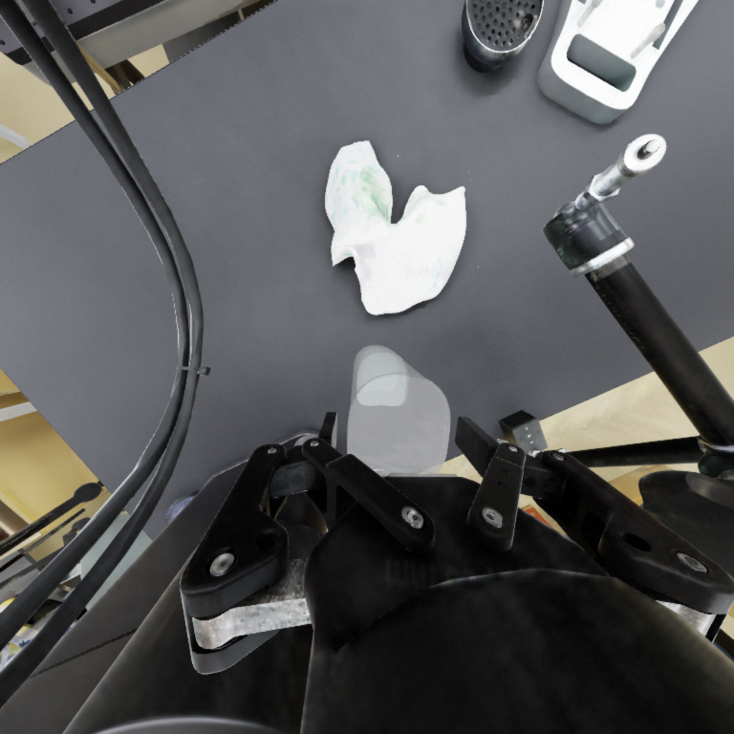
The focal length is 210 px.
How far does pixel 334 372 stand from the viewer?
14.26 inches

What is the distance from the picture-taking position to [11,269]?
312 millimetres

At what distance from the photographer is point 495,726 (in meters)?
0.021

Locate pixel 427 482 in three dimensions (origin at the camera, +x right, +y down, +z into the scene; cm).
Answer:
(2.4, 4.6, 8.7)

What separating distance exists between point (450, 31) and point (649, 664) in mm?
532

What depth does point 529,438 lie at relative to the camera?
1.184ft

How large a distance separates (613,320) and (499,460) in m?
0.464

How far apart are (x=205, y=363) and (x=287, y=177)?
30.5 cm

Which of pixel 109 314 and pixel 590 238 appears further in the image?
pixel 109 314

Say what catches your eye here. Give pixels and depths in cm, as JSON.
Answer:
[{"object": "white board", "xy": [640, 39], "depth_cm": 26.7}]

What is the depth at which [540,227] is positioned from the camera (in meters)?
0.328

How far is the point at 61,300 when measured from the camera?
323 mm

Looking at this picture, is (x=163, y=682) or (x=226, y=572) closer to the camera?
(x=226, y=572)

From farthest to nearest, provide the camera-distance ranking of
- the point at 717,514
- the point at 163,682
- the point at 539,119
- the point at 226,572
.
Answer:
the point at 539,119 > the point at 717,514 > the point at 163,682 > the point at 226,572

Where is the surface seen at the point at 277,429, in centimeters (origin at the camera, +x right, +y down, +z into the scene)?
(-15.8, 11.1, 38.0)

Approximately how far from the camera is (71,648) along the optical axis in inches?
6.72

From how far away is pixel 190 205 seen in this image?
0.998 ft

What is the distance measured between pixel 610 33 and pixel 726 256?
1.227 feet
